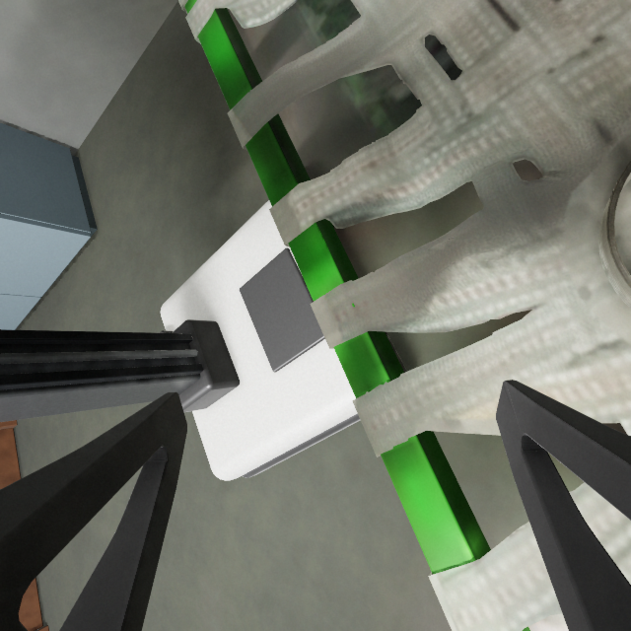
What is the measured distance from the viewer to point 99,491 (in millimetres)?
76

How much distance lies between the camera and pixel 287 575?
99.9cm

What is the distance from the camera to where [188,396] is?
0.817m

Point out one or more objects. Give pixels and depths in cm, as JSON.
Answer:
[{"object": "large metal ring", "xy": [606, 233], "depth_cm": 22.5}]

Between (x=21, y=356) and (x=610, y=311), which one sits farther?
(x=21, y=356)

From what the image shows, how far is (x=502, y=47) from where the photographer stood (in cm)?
29.1

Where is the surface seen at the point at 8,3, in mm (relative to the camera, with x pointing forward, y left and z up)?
(1215, 915, 930)

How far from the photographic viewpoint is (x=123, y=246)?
149.0 centimetres

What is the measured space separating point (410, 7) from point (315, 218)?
187mm

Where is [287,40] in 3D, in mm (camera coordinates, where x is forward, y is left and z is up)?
(1092, 75, 735)

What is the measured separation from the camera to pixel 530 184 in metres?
0.274

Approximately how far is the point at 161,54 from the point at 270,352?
124.3 centimetres

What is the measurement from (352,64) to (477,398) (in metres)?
0.286

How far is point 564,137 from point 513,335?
14.8 centimetres

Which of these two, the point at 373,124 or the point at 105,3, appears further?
the point at 105,3

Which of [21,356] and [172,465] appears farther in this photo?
[21,356]

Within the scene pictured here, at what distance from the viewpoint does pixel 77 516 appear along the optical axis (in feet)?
0.230

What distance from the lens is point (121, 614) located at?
85 mm
